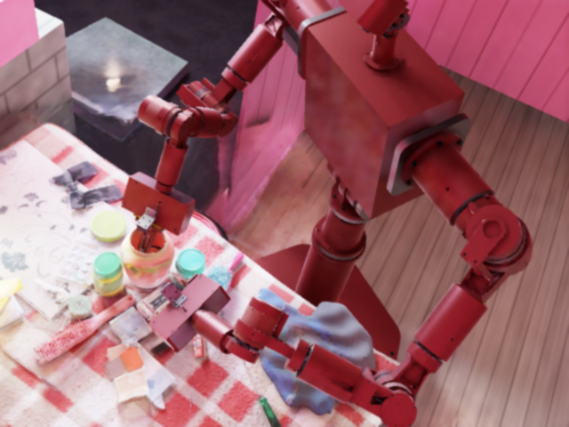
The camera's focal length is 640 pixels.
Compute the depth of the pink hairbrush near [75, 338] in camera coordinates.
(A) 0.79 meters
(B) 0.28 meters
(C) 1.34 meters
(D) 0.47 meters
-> C
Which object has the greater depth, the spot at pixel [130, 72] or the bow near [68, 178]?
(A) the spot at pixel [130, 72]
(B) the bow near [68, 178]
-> A
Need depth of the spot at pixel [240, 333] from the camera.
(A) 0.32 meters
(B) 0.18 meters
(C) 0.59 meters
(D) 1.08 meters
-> D
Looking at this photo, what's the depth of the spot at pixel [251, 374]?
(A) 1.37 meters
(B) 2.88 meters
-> A
